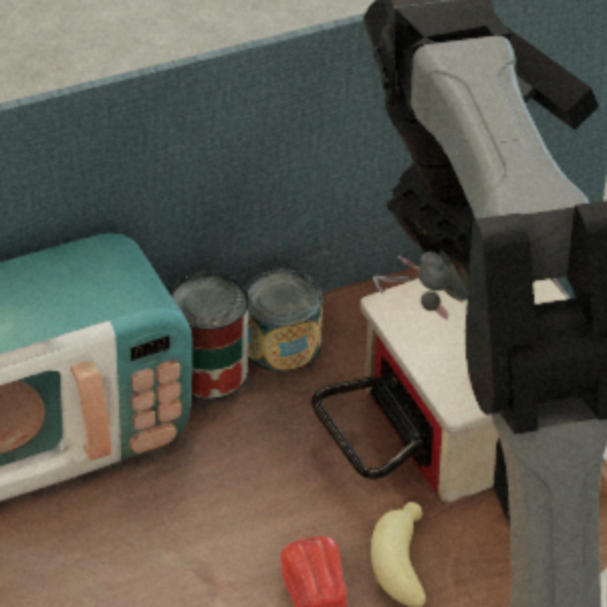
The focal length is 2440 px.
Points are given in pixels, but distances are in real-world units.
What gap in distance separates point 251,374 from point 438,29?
481mm

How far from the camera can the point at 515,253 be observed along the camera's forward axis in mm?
1434

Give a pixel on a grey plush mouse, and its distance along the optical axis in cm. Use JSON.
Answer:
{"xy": [444, 279], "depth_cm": 180.8}

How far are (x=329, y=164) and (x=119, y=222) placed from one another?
0.591 feet

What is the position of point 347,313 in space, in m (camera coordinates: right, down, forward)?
(0.037, 0.008, 2.044)

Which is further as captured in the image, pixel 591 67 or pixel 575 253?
pixel 591 67

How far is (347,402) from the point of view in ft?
6.47

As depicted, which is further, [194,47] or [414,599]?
[194,47]

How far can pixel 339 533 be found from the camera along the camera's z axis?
1876 millimetres

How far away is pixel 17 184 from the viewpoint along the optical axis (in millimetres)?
1836

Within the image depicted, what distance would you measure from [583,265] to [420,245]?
14.24 inches

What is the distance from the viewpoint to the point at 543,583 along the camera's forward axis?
1.52 metres

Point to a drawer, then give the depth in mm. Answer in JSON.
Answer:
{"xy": [384, 386], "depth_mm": 1919}

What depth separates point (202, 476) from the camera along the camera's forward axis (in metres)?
1.91

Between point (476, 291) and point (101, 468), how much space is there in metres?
0.54

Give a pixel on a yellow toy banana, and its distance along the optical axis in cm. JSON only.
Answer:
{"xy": [398, 539], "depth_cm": 183.9}

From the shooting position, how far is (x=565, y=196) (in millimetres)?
1465

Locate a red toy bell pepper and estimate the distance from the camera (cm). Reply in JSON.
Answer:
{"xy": [303, 567], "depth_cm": 180.0}

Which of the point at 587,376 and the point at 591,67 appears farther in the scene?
the point at 591,67

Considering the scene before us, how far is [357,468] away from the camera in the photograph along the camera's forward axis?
186.9cm

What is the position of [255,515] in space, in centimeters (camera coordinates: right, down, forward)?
(-3.7, 16.3, 188.7)
